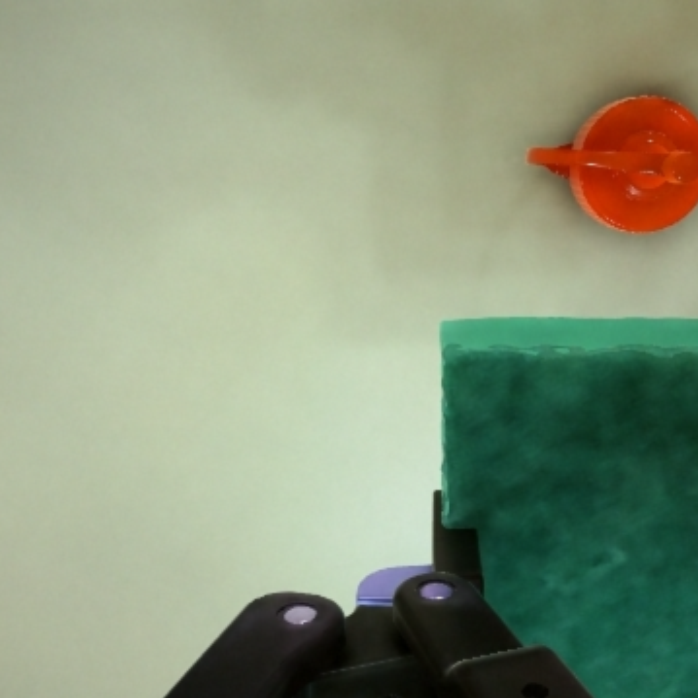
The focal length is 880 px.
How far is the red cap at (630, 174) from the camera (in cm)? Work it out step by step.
Physical size ≈ 4.2 cm
Edges: (596, 112), (661, 229)
Size in pixels = sqrt((661 - 596)^2 + (229 - 112)^2) = 134 px
Depth = focal length * physical size / size in pixels = 880 * 4.2 / 134 = 27.6 cm
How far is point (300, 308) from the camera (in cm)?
29.7
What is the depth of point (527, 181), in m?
0.29
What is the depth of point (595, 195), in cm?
27.3
